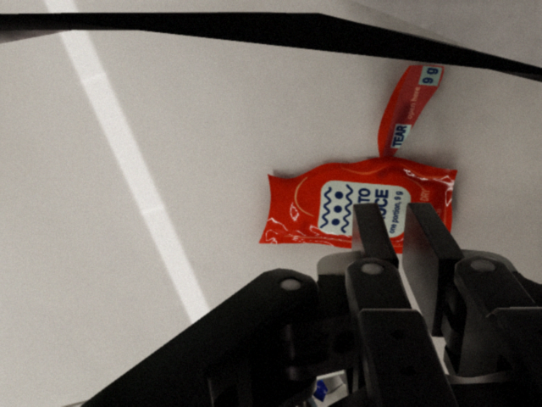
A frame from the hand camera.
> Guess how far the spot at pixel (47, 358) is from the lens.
9.6 in.
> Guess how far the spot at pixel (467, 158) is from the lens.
7.9 in.
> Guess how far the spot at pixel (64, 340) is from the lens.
9.4 in.
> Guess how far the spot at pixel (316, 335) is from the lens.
4.7 in.
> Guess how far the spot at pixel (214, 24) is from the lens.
2.0 in.
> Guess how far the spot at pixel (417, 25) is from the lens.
7.2 in.
